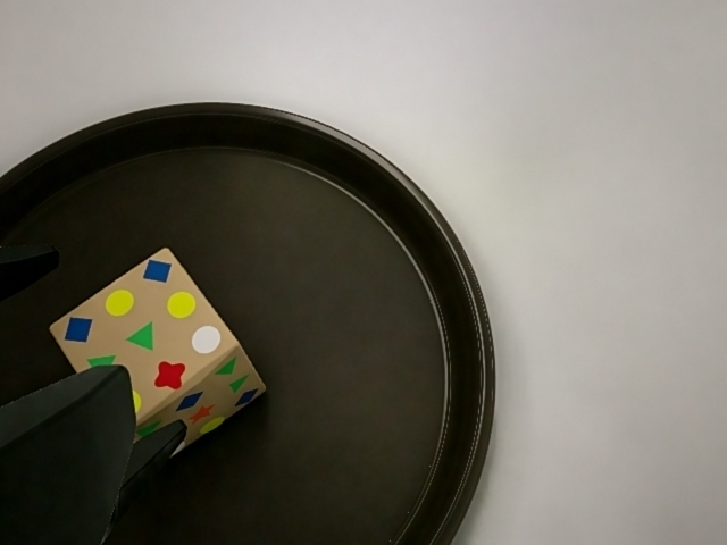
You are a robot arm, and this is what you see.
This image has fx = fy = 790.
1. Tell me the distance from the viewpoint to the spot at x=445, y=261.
Maybe 36 cm.
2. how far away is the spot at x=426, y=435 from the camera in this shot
34 cm.
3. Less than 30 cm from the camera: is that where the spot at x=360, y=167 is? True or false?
False
